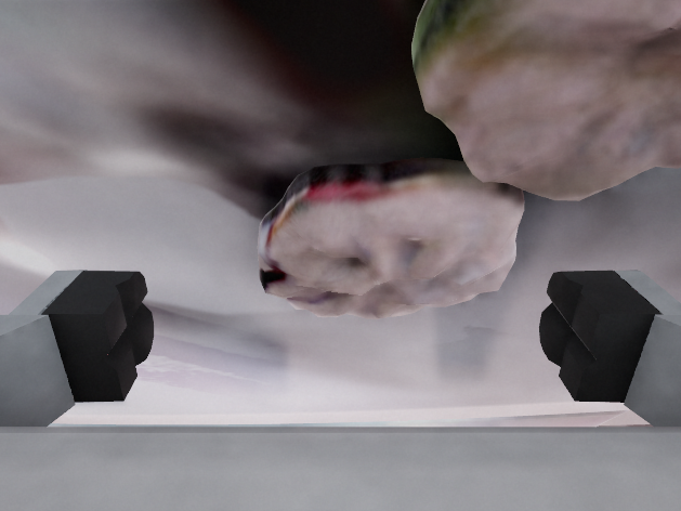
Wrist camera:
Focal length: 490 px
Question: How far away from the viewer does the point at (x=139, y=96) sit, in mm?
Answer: 92 millimetres

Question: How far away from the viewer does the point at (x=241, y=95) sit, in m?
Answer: 0.092 metres

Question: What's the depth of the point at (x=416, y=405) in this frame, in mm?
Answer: 371 millimetres

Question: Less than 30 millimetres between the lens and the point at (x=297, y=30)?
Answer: no

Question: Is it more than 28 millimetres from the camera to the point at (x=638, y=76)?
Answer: yes

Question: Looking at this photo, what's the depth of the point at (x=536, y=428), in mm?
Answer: 44 millimetres

